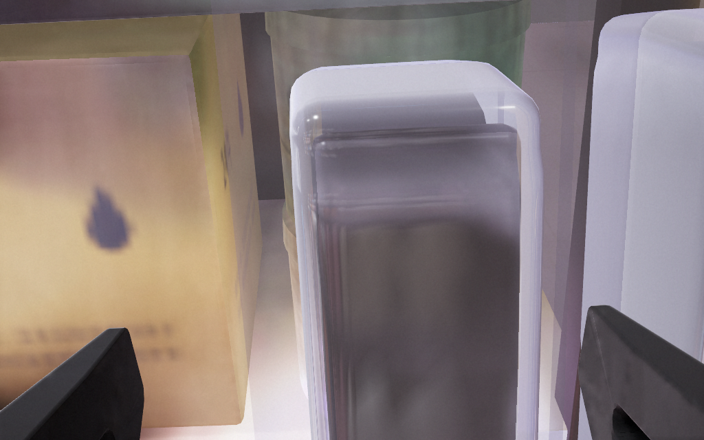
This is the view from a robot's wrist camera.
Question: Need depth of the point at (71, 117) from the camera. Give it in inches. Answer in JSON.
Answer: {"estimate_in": 13.3}

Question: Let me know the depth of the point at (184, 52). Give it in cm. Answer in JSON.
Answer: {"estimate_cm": 33.1}

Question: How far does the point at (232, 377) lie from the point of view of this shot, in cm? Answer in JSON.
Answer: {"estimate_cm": 40.4}

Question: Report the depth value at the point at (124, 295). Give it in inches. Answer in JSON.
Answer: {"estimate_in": 14.9}

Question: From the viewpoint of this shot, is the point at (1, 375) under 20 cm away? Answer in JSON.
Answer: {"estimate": false}

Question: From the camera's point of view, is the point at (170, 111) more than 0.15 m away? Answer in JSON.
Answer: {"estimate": true}

